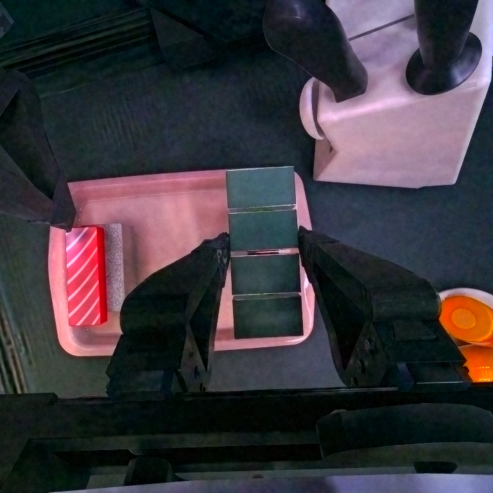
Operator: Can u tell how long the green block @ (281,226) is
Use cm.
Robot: 3.7 cm
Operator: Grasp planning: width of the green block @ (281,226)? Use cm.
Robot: 2.2 cm
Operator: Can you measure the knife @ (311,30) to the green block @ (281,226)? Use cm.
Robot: 8.1 cm
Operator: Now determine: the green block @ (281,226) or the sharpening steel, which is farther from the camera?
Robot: the green block
